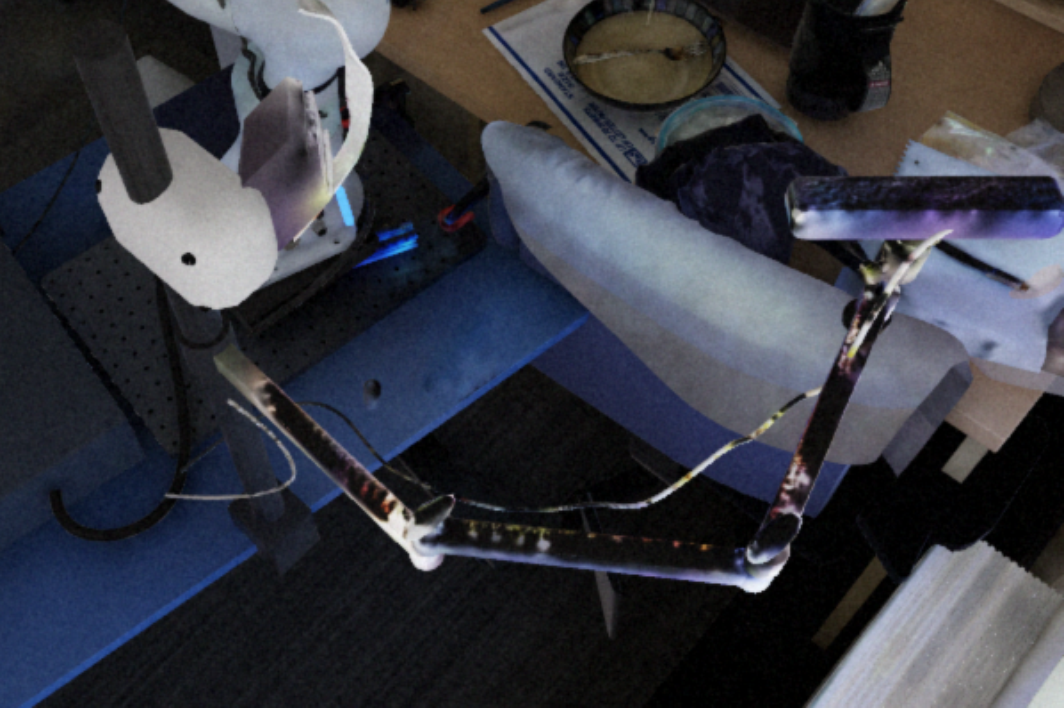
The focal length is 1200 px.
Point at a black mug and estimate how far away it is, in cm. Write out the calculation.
Position in the image: (856, 79)
Edges: (797, 29), (889, 45)
Span in pixels = √((889 - 797)² + (45 - 29)²) = 93 px
Actual span ≈ 10.6 cm
Distance = focal length × actual span / span in pixels = 1200 × 10.6 / 93 = 136.8 cm
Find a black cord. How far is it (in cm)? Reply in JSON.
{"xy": [182, 463], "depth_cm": 128.2}
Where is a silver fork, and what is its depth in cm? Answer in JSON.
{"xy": [671, 56], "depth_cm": 149.1}
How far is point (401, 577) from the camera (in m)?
1.99
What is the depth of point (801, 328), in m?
1.15
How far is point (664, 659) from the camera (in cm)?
188.9
